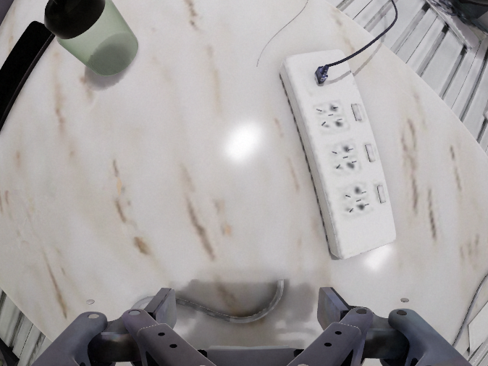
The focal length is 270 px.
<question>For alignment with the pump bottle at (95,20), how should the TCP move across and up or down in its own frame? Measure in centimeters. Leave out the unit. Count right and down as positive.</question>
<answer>[-13.2, -22.0]</answer>
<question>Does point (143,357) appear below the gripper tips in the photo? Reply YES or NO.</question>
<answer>YES</answer>
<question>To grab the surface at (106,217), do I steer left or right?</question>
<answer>left</answer>
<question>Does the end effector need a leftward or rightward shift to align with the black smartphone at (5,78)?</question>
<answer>left</answer>
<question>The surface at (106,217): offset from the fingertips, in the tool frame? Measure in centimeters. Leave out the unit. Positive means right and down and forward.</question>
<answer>[-15.3, -3.9, 11.3]</answer>
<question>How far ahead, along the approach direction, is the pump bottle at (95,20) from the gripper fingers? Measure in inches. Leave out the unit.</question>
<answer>0.9</answer>
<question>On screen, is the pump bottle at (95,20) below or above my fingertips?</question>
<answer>above</answer>
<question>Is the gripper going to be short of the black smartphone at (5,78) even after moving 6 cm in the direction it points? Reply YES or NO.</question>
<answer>YES</answer>
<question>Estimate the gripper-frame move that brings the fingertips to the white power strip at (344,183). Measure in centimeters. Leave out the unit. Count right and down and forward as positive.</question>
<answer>[9.5, -7.4, 8.8]</answer>
